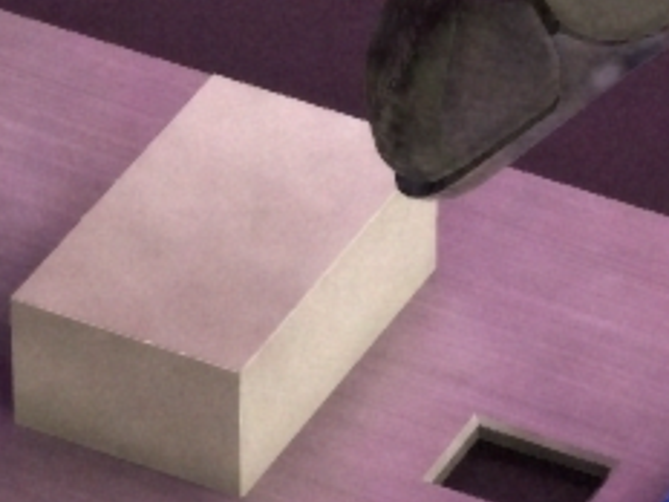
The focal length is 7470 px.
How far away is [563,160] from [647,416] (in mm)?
41

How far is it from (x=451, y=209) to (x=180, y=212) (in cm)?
3.3

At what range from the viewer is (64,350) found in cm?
62.3

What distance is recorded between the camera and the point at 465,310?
2.109 ft

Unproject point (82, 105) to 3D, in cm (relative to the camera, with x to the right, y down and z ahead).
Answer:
(-2.3, -1.3, 66.6)

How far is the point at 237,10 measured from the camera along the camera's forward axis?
68.4 centimetres

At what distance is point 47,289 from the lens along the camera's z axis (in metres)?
0.623

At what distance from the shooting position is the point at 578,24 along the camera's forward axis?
58.4cm

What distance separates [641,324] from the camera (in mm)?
641

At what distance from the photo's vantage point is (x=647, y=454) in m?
0.627

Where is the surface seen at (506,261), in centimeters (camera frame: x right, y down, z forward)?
(1.5, 0.1, 64.8)

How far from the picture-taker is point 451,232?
0.652m

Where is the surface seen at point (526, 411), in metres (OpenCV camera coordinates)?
(0.016, 0.014, 0.632)

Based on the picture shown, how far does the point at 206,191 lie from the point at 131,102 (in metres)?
0.035

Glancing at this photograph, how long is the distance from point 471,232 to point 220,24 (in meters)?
0.042

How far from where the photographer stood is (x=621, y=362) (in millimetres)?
637
